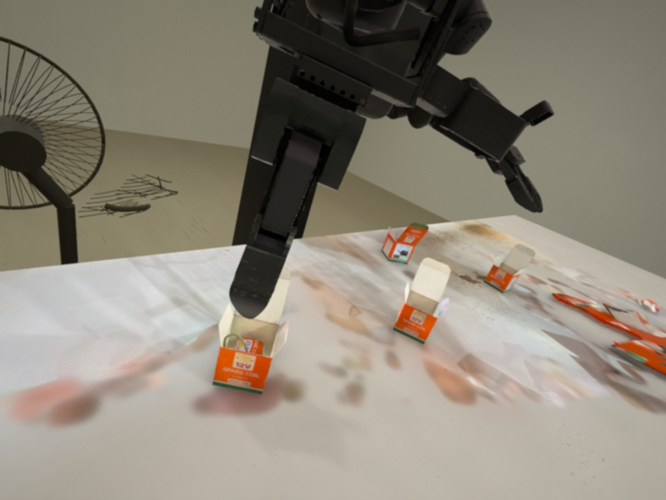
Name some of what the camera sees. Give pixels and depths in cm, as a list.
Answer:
- flat orange sheet [569, 300]: 78.7 cm
- orange box [425, 294]: 50.1 cm
- black pedestal fan [21, 152]: 70.9 cm

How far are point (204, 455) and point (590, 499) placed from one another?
36.9 centimetres

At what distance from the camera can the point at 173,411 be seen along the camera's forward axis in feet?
0.91

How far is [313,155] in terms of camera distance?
191 millimetres

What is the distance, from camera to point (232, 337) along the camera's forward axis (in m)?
0.35

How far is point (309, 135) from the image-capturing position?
19.5cm

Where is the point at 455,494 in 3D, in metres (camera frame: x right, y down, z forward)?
(0.106, 0.212, 0.286)

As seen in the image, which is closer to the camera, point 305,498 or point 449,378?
point 305,498

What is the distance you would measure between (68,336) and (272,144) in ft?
0.94

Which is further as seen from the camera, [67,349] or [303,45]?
[67,349]

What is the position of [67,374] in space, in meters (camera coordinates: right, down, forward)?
(-0.224, 0.105, 0.279)

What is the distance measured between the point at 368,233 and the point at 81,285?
23.57 inches

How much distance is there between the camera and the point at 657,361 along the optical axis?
0.63 m

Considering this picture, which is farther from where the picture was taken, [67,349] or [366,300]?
[366,300]

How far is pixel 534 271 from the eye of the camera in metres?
0.97

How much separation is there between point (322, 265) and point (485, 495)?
39.1 centimetres

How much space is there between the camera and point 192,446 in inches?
10.15

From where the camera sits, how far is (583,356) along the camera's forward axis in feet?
1.92
